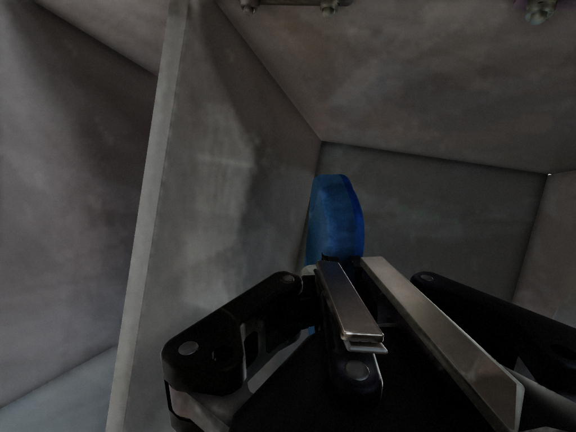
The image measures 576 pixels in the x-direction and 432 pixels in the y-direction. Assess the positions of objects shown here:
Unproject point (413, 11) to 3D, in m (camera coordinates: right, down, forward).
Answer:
(0.044, -0.073, 0.102)

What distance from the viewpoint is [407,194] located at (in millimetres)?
349

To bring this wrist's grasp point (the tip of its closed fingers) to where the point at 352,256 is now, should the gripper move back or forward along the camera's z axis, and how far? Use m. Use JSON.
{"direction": "back", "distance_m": 0.027}

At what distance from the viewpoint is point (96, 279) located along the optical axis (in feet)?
0.731

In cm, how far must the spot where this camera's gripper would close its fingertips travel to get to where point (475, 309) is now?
7.8

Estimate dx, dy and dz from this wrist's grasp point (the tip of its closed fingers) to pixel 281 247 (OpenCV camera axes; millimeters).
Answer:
(-34, 11, 132)

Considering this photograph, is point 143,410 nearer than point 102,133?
Yes

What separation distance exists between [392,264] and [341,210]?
24.7cm

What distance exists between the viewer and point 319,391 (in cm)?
6.8

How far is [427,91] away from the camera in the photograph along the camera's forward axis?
0.540 feet

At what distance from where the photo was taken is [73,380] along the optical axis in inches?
8.22

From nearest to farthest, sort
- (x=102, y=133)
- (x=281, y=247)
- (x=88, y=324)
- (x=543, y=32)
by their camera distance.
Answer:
(x=543, y=32), (x=102, y=133), (x=88, y=324), (x=281, y=247)

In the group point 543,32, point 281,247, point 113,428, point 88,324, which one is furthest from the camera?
point 281,247

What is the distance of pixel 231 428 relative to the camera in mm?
62

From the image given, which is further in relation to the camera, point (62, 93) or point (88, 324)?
point (88, 324)

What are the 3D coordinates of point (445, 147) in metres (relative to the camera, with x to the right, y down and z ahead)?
(0.155, -0.068, 0.280)

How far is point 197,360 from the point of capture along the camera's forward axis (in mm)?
74

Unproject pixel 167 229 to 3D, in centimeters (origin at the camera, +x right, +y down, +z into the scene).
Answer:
(-5.1, 0.6, 12.0)

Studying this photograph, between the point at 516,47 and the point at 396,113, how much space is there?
104mm

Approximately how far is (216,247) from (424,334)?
0.392ft

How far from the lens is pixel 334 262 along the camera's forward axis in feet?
0.394

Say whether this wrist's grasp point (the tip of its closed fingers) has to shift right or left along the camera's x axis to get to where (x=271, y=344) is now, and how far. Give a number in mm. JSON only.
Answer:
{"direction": "left", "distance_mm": 34}

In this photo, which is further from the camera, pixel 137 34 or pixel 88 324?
pixel 88 324

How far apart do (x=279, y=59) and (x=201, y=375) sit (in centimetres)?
15.7

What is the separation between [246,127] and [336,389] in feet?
0.467

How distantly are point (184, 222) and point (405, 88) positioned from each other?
14.3 cm

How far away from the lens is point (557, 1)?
0.083 meters
